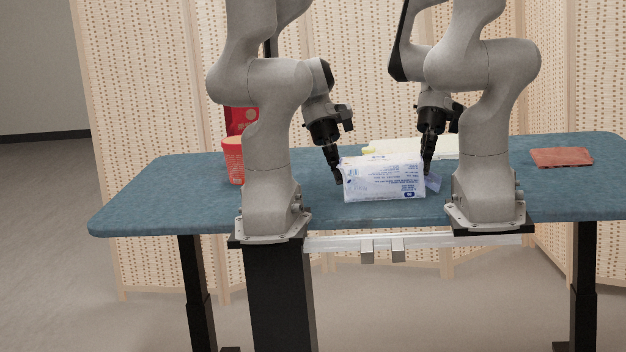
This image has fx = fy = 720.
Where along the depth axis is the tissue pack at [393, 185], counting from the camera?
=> roughly 1.81 metres
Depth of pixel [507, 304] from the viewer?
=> roughly 2.79 metres
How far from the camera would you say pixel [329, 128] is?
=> roughly 1.88 metres
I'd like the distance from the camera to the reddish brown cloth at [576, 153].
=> roughly 2.05 metres
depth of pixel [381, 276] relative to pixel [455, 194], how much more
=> roughly 1.49 metres
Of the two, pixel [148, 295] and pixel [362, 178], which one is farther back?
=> pixel [148, 295]
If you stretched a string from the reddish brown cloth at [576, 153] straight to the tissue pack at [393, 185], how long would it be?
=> roughly 0.60 metres
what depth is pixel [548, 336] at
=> roughly 2.54 metres
